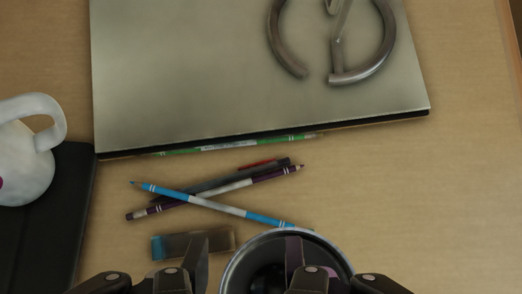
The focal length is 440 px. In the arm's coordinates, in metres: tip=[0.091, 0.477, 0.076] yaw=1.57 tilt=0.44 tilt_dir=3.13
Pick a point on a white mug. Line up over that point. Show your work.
White mug: pixel (20, 184)
Where the gripper would land: (250, 269)
Offset right in the picture ≈ -0.200 m
Offset up in the picture ≈ 0.070 m
Picture right, in the arm's axes = (cos(yaw), sin(yaw)) = (cos(1.57), sin(1.57)) = (0.001, 1.000)
Picture up, in the arm's axes = (-sin(yaw), cos(yaw)) = (-1.000, 0.001)
Move = offset right * picture right + offset up * picture up = -0.200 * (0.001, 1.000) + 0.070 * (-1.000, 0.001) = (-0.070, -0.200) m
Goal = tip + move = (0.091, 0.477) + (-0.070, -0.200) = (0.021, 0.277) m
Length of the move = sqrt((-0.070)^2 + (-0.200)^2) = 0.212 m
Lined up before moving (within 0.02 m)? 0.212 >= 0.02, so no
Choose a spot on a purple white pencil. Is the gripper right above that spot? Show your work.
Purple white pencil: pixel (264, 177)
Where the gripper would land: (250, 269)
Offset right in the picture ≈ 0.012 m
Offset up in the picture ≈ 0.091 m
Picture right, in the arm's axes = (cos(yaw), sin(yaw)) = (cos(1.57), sin(1.57)) = (0.001, 1.000)
Picture up, in the arm's axes = (-sin(yaw), cos(yaw)) = (-1.000, 0.001)
Move = offset right * picture right + offset up * picture up = 0.012 * (0.001, 1.000) + 0.091 * (-1.000, 0.001) = (-0.091, 0.012) m
Goal = tip + move = (0.091, 0.477) + (-0.091, 0.012) = (0.000, 0.489) m
Length of the move = sqrt((-0.091)^2 + 0.012^2) = 0.092 m
Lined up (within 0.02 m)? 0.092 >= 0.02, so no
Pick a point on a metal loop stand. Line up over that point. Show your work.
Metal loop stand: pixel (342, 77)
Where the gripper would land: (250, 269)
Offset right in the picture ≈ 0.093 m
Offset up in the picture ≈ 0.191 m
Picture right, in the arm's axes = (cos(yaw), sin(yaw)) = (cos(1.57), sin(1.57)) = (0.001, 1.000)
Picture up, in the arm's axes = (-sin(yaw), cos(yaw)) = (-1.000, 0.001)
Move = offset right * picture right + offset up * picture up = 0.093 * (0.001, 1.000) + 0.191 * (-1.000, 0.001) = (-0.191, 0.093) m
Goal = tip + move = (0.091, 0.477) + (-0.191, 0.093) = (-0.100, 0.570) m
Length of the move = sqrt((-0.191)^2 + 0.093^2) = 0.212 m
Lined up before moving (within 0.02 m)? 0.212 >= 0.02, so no
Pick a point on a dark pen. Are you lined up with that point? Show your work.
Dark pen: pixel (267, 167)
Where the gripper would land: (250, 269)
Offset right in the picture ≈ 0.016 m
Offset up in the picture ≈ 0.102 m
Picture right, in the arm's axes = (cos(yaw), sin(yaw)) = (cos(1.57), sin(1.57)) = (0.001, 1.000)
Picture up, in the arm's axes = (-sin(yaw), cos(yaw)) = (-1.000, 0.001)
Move = offset right * picture right + offset up * picture up = 0.016 * (0.001, 1.000) + 0.102 * (-1.000, 0.001) = (-0.102, 0.016) m
Goal = tip + move = (0.091, 0.477) + (-0.102, 0.016) = (-0.011, 0.493) m
Length of the move = sqrt((-0.102)^2 + 0.016^2) = 0.103 m
Lined up (within 0.02 m)? 0.103 >= 0.02, so no
